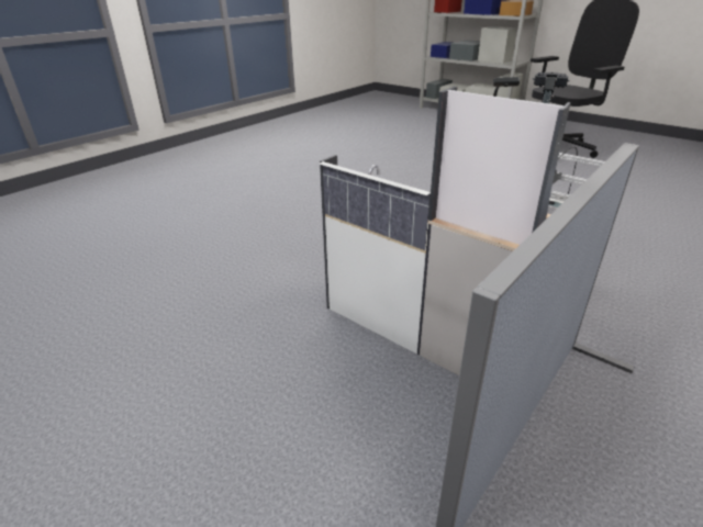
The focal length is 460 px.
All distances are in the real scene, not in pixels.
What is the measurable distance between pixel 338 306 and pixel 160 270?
3.312ft

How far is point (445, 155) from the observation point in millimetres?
1429

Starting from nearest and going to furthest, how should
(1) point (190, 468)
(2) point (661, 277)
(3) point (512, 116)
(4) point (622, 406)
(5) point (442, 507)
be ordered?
1. (5) point (442, 507)
2. (3) point (512, 116)
3. (1) point (190, 468)
4. (4) point (622, 406)
5. (2) point (661, 277)

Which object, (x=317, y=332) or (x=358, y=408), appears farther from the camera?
(x=317, y=332)

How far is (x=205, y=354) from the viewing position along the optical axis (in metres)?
1.871

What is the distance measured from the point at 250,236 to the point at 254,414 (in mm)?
1316

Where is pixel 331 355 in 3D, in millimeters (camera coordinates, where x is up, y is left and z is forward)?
(-369, 82, 1858)

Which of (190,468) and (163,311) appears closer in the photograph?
(190,468)

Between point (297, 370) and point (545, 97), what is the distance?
51.04 inches

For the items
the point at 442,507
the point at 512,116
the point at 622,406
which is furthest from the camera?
the point at 622,406

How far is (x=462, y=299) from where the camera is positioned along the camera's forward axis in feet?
5.203

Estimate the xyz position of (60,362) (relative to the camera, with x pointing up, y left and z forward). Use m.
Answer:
(-0.395, 1.156, 1.838)

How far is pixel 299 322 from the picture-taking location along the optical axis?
2036 mm

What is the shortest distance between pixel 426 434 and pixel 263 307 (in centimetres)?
95.5

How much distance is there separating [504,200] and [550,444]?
807 mm

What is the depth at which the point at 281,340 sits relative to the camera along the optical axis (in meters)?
1.933

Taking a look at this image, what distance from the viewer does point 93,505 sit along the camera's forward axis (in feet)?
4.396

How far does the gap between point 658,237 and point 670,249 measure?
13.7 centimetres

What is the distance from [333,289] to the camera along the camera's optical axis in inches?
80.04

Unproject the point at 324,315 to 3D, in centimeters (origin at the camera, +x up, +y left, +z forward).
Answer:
(-23.4, 12.1, 207.3)

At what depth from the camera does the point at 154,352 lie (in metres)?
1.880

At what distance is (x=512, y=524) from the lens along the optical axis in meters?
1.281

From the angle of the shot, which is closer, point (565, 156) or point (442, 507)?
point (442, 507)
